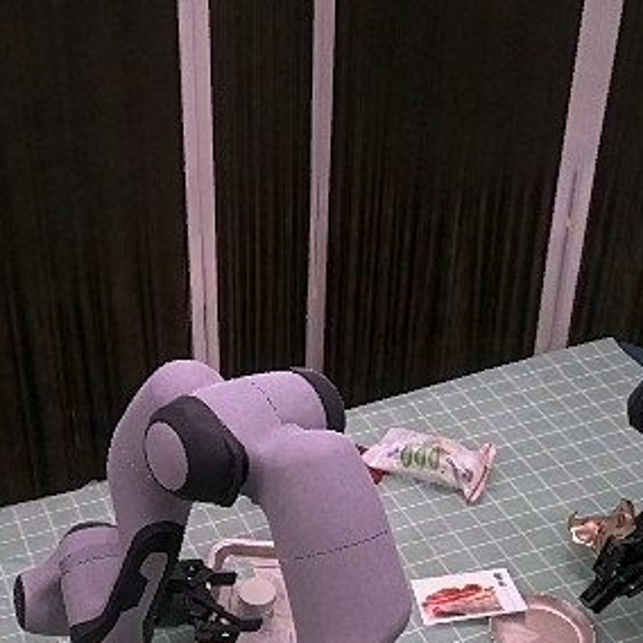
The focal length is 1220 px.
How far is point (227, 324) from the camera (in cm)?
217.2
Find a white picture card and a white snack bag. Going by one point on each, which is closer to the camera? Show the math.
White picture card: at (438, 592), depth ≈ 173.8 cm
White snack bag: at (383, 456), depth ≈ 196.4 cm
Compare the depths: 173.8 < 196.4
Closer: white picture card
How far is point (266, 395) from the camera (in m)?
1.189
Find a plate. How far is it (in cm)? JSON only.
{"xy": [567, 639], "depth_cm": 165.8}
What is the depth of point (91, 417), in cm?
223.1
